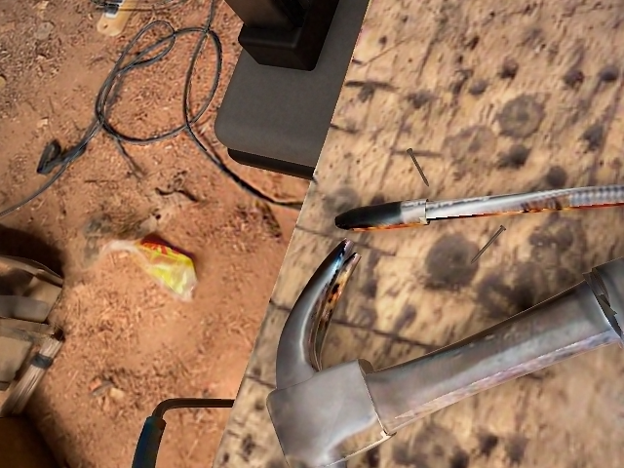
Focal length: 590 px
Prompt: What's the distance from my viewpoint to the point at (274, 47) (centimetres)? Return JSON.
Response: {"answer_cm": 101.7}

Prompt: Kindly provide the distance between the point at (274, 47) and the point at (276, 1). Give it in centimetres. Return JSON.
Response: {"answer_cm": 9.5}

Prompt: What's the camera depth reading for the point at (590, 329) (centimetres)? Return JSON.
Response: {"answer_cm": 22.8}

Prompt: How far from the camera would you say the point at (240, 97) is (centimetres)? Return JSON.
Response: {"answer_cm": 111.9}

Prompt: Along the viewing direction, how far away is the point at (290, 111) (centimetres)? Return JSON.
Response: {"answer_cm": 106.5}

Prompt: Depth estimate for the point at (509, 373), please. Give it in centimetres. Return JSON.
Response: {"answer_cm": 24.1}

